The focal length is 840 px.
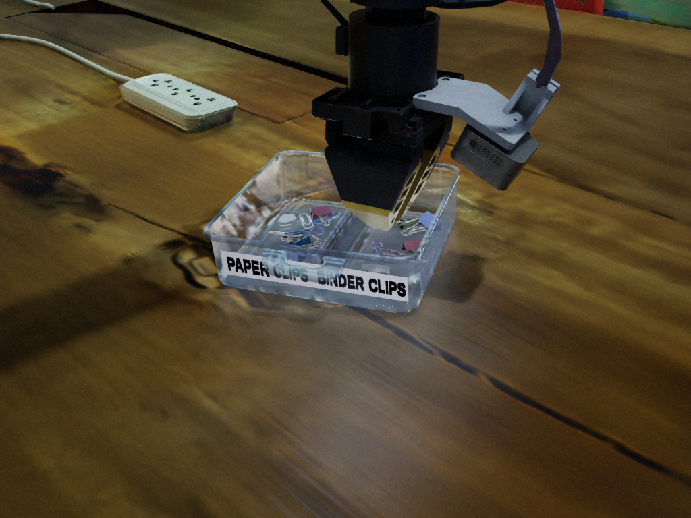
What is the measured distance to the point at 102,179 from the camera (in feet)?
2.402

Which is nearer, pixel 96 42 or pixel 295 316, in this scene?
pixel 295 316

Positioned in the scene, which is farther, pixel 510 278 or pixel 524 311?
pixel 510 278

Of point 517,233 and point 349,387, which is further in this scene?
point 517,233

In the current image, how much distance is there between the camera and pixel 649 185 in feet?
2.292

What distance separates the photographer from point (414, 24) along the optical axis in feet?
1.661

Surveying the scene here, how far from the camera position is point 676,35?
1.069 m

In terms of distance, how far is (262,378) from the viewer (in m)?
0.489

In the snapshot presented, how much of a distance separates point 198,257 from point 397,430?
230 millimetres

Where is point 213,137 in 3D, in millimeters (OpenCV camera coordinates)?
(-126, -116, 808)

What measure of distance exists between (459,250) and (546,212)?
93 mm

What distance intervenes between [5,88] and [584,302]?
70.5 centimetres

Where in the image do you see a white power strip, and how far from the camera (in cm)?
[181, 106], 83.1 cm

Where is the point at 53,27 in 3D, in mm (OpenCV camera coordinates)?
(-404, -321, 1167)

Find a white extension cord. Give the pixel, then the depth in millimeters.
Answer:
(101,69), 980 millimeters

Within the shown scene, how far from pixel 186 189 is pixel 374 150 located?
23.0 centimetres

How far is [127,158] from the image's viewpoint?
2.527ft

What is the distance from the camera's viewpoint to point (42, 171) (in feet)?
2.455

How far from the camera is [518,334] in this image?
521mm
